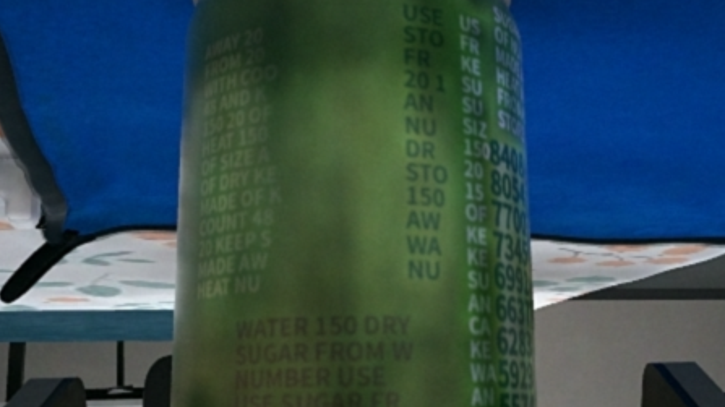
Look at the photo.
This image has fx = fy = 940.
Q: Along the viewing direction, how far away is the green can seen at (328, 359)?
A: 4.8 inches
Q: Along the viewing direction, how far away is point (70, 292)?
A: 22.7 inches
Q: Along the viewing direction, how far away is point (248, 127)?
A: 5.2 inches
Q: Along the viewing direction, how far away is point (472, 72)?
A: 5.4 inches
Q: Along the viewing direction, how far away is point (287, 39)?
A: 5.3 inches
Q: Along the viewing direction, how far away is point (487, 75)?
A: 5.5 inches
